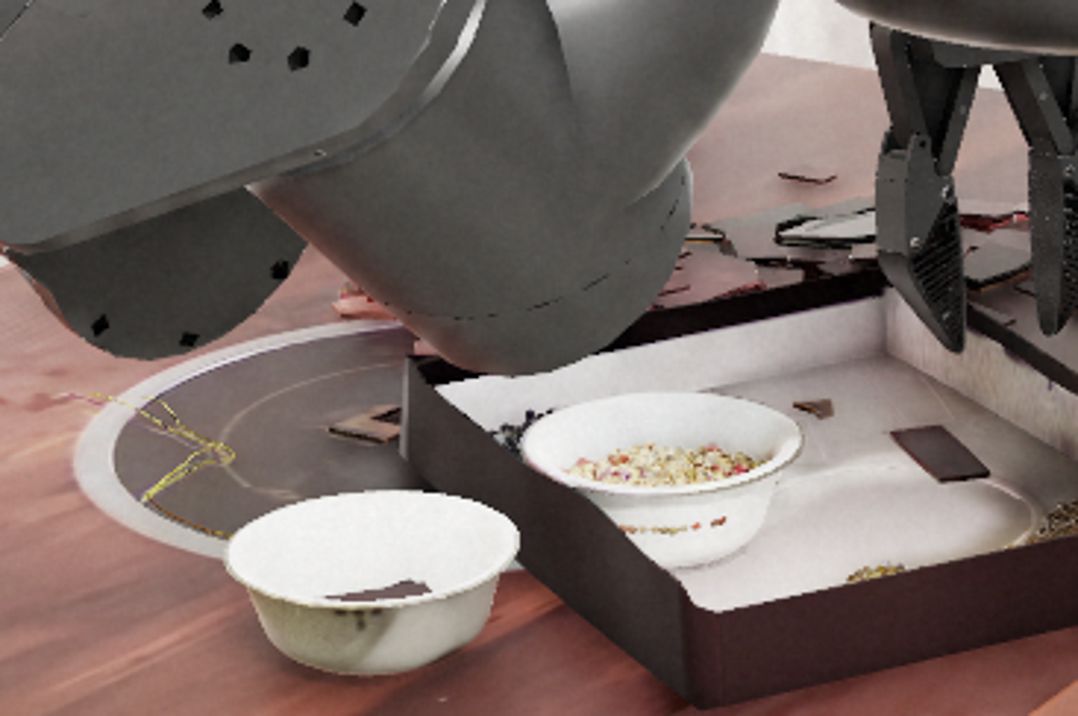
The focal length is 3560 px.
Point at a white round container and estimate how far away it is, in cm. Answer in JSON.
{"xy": [292, 576], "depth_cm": 136.5}
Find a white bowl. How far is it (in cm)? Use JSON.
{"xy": [612, 421], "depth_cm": 144.4}
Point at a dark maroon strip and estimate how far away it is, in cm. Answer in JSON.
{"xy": [912, 441], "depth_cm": 150.1}
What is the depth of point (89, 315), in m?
0.82
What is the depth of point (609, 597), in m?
1.33
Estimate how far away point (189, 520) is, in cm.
147.6
